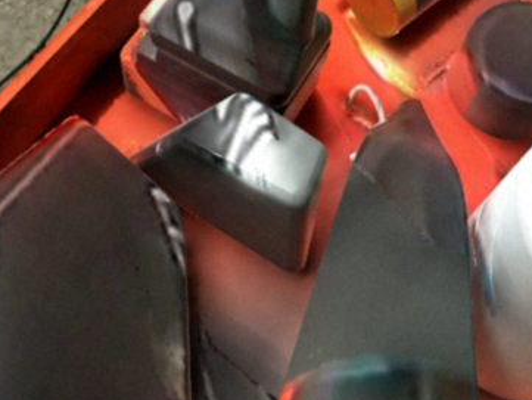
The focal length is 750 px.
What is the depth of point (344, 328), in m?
0.317
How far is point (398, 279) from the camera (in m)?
0.321
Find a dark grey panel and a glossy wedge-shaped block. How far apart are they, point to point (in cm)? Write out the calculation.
Dark grey panel: pixel (403, 230), depth ≈ 34.0 cm
Glossy wedge-shaped block: pixel (267, 189), depth ≈ 34.9 cm
Difference in the image plane ≈ 6.4 cm
Depth difference = 34.9 - 34.0 = 0.9 cm
Distance = √(difference in the image plane² + depth difference²) = √(6.4² + 0.9²) = 6.5 cm
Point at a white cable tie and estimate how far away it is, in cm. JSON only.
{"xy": [382, 118], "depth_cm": 44.8}
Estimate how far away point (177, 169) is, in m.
0.387
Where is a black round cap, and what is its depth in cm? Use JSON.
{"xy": [519, 53], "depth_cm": 44.3}
